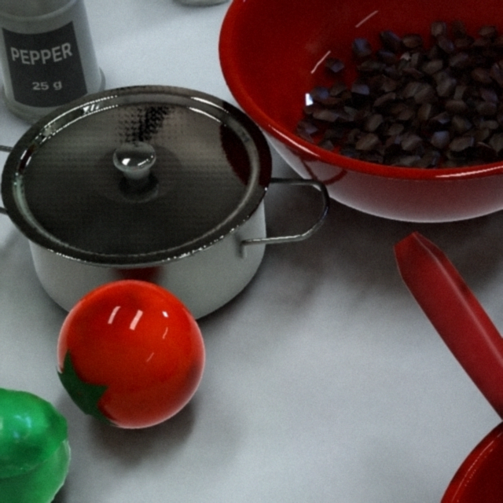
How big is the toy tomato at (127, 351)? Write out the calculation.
Real span ≈ 5.0 cm
Opposite edges: (89, 293), (171, 416)
Span in pixels = sqrt((171 - 89)^2 + (416 - 293)^2) = 148 px
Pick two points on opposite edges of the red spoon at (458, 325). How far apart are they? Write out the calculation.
Real span ≈ 1.6 cm
Opposite edges: (440, 338), (483, 309)
Span in pixels = sqrt((483 - 440)^2 + (338 - 309)^2) = 52 px
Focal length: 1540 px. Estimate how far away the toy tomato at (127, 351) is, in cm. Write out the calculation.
Distance from the camera = focal length * real span / span in pixels = 1540 * 5.0 / 148 = 52.0 cm
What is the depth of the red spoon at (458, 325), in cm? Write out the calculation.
Distance from the camera = focal length * real span / span in pixels = 1540 * 1.6 / 52 = 47.4 cm
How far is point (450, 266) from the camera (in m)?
0.46
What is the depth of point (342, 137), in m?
0.63
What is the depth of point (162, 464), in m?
0.53
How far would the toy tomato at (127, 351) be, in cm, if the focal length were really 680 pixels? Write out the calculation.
Distance from the camera = focal length * real span / span in pixels = 680 * 5.0 / 148 = 23.0 cm
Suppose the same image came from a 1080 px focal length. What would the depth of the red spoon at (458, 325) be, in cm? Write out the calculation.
Distance from the camera = focal length * real span / span in pixels = 1080 * 1.6 / 52 = 33.2 cm
